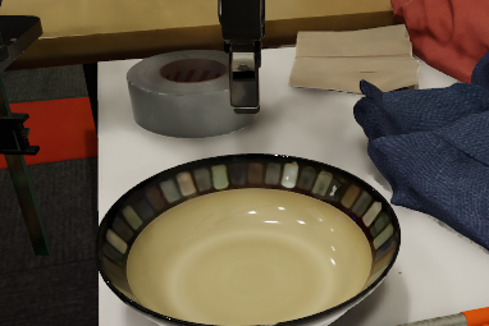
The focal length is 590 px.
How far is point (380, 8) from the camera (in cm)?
98.1
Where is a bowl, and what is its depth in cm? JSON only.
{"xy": [234, 237], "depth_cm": 46.2}
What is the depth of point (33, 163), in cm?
201.2
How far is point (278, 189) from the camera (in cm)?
47.6
